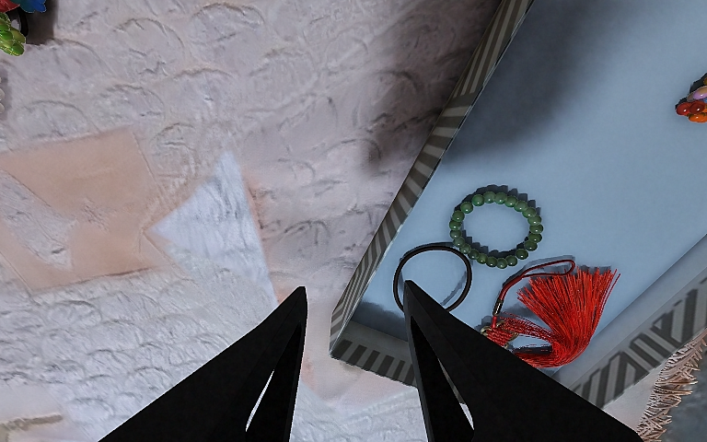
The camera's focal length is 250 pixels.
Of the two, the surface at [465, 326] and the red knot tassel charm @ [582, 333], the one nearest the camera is the surface at [465, 326].
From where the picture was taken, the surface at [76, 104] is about 149 millimeters away.
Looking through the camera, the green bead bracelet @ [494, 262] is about 182 millimeters away.
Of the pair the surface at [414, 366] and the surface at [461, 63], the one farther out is the surface at [461, 63].
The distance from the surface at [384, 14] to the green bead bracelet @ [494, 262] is 171 millimeters.
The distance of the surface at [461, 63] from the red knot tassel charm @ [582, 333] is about 220 millimeters.
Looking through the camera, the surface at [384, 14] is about 136 millimeters away.
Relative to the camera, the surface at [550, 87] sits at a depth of 149 millimeters.
